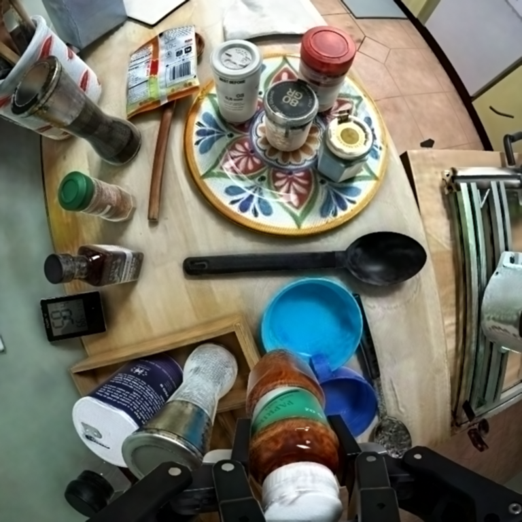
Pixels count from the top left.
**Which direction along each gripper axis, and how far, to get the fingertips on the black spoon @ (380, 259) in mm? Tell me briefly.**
138 mm to the right, 101 mm up and 193 mm forward.

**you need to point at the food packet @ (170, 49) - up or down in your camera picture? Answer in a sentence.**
That's a move up.

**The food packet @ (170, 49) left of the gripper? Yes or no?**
Yes.

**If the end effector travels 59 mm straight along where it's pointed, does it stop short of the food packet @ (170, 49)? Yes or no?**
Yes.

